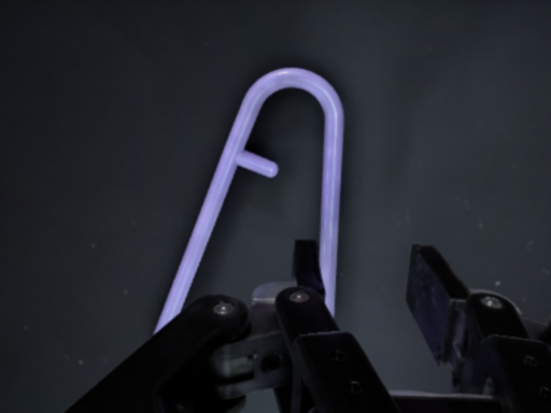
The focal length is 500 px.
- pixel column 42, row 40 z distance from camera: 6.9 inches
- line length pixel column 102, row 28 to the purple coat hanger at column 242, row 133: 2.4 inches
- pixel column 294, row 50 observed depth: 7.0 inches
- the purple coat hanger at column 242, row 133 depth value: 7.1 inches
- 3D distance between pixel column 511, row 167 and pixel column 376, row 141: 2.1 inches
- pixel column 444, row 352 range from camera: 5.4 inches
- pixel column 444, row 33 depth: 7.0 inches
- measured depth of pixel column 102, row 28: 6.9 inches
